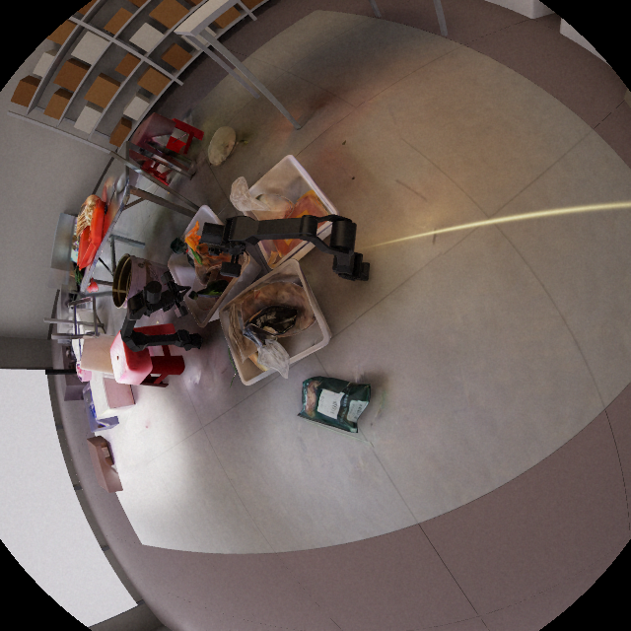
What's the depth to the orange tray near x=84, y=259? about 92.5 centimetres
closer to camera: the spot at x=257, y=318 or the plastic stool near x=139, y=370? the spot at x=257, y=318
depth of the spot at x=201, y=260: about 108.9 centimetres
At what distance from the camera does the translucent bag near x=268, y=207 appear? about 99.0 centimetres
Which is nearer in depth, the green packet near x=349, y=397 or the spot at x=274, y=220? the spot at x=274, y=220
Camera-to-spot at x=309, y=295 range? about 87.4 centimetres
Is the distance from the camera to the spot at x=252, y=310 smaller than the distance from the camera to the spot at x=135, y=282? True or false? true
